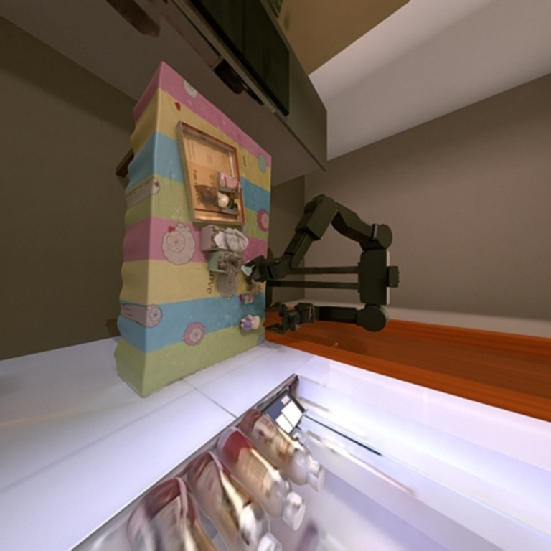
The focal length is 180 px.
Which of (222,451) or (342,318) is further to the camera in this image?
(342,318)

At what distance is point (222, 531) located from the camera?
0.888 feet

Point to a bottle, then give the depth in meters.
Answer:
[239,527], 0.259 meters

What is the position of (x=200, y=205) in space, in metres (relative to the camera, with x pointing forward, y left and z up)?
(0.667, 0.271, 0.253)

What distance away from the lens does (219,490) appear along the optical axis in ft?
0.986

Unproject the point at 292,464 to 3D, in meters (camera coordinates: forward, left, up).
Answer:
(0.350, -0.032, -0.359)

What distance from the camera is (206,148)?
0.687m

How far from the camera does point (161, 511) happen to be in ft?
0.877

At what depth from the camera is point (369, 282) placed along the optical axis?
35.26 inches

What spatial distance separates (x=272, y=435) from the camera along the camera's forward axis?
0.400m

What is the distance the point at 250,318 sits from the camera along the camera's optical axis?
0.834 m

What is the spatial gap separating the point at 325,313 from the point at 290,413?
61.3 centimetres

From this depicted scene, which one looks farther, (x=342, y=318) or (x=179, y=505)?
(x=342, y=318)

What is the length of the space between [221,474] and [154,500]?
0.322 ft

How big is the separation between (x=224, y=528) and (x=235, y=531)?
2.5 cm

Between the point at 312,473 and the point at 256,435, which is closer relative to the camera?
the point at 312,473

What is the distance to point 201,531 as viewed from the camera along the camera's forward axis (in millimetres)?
261

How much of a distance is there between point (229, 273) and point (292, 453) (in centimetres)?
51.0
